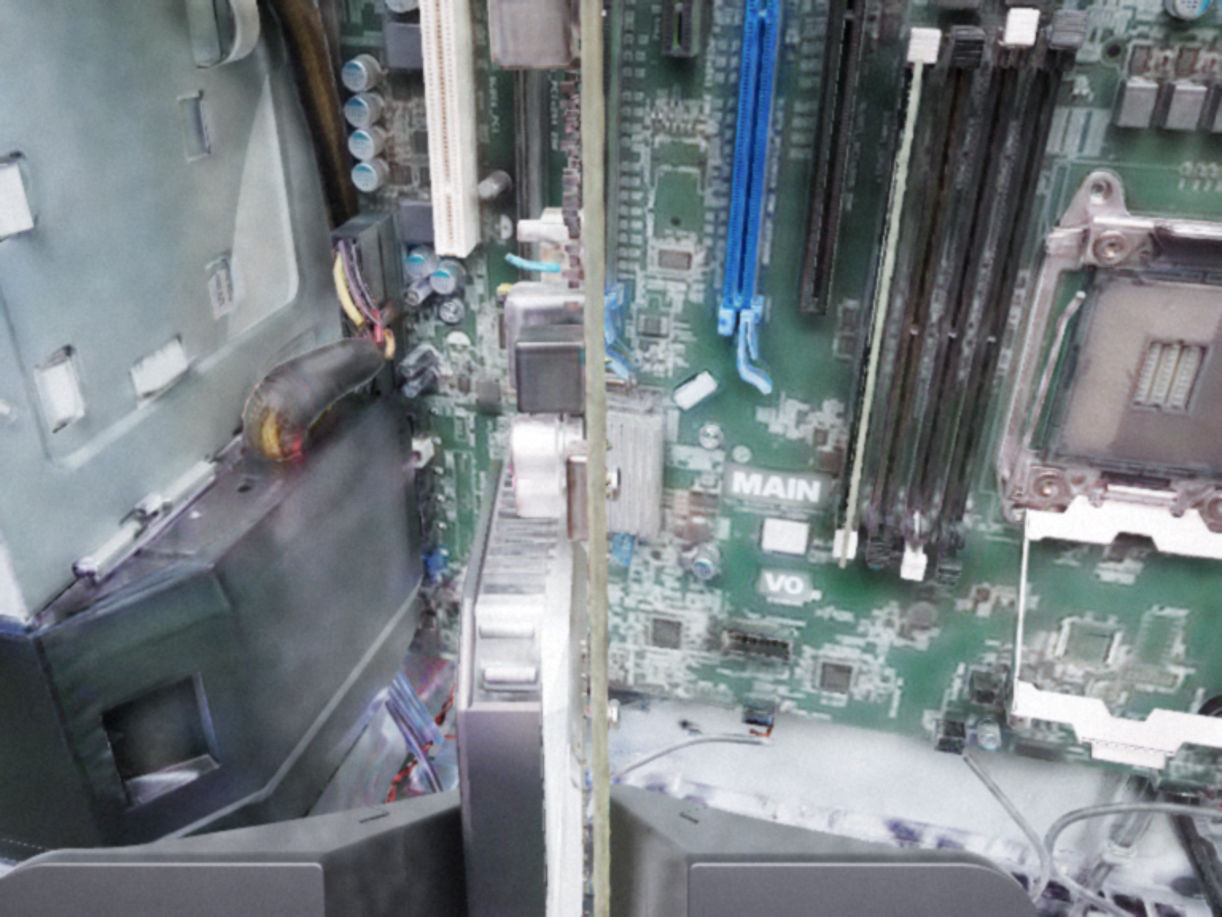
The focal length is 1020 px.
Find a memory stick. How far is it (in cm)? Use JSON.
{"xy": [877, 327], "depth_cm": 25.1}
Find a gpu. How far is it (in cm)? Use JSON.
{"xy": [538, 596], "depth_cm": 11.0}
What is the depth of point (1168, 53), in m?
0.238
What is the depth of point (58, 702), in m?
0.210
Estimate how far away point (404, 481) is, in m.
0.307
